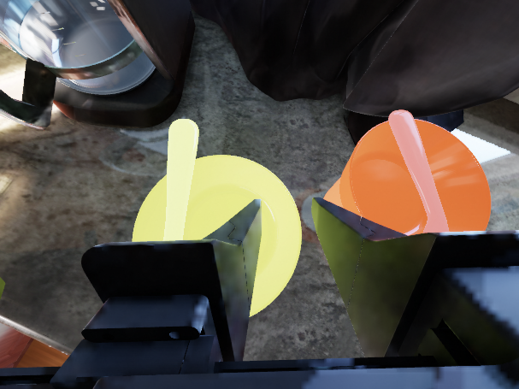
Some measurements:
TCP correction for the pinkish-red plastic table knife at (x=421, y=177): right: 0.110 meters, then up: 0.005 meters
TCP correction for the yellow plastic table knife at (x=178, y=143): left: 0.078 meters, then up: 0.030 meters
TCP correction for the point at (x=121, y=4): left: 0.143 meters, then up: 0.139 meters
TCP correction for the point at (x=29, y=91): left: 0.279 meters, then up: 0.070 meters
